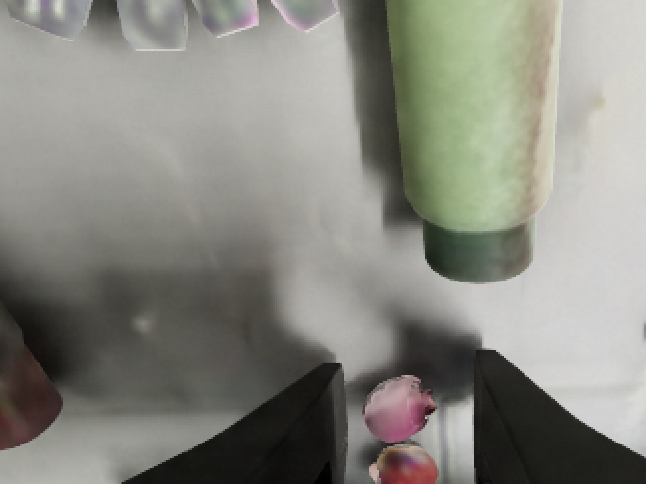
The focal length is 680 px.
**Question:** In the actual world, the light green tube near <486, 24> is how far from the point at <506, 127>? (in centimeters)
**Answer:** About 1.0cm apart.

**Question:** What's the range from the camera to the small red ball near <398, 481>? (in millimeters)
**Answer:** Its depth is about 103mm.

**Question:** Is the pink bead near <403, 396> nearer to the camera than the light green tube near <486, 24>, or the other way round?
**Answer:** The light green tube is closer.

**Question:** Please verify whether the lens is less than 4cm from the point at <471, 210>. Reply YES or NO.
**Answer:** NO

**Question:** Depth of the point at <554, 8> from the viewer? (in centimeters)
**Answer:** It's roughly 5.9cm from the lens.

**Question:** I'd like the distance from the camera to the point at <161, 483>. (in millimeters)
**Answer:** Roughly 56mm.

